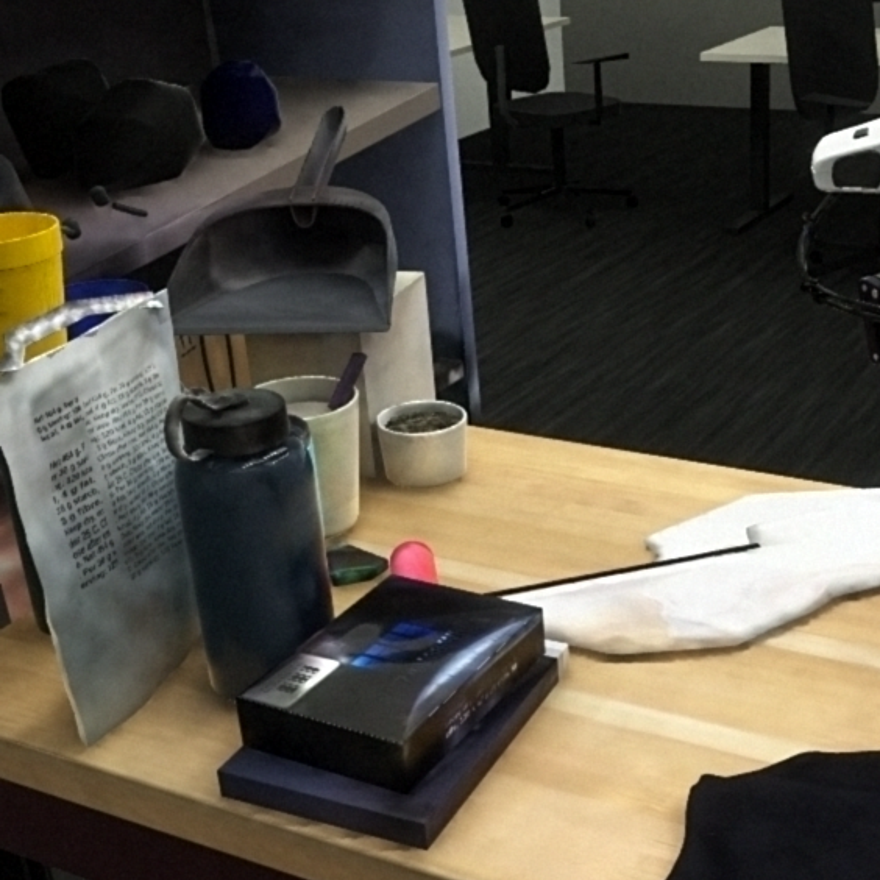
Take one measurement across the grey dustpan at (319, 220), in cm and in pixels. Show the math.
Physical size ≈ 18.1 cm
Edge pixels: (201, 222), (389, 219)
Size in the image = sqrt((389 - 201)^2 + (222 - 219)^2) = 188 px
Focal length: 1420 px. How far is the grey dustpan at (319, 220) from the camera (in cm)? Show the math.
Depth = focal length * physical size / size in the image = 1420 * 18.1 / 188 = 136.7 cm
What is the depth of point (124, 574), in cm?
96.0
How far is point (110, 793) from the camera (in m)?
0.933
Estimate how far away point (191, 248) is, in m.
1.323
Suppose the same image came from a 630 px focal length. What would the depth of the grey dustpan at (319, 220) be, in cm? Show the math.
Depth = focal length * physical size / size in the image = 630 * 18.1 / 188 = 60.7 cm
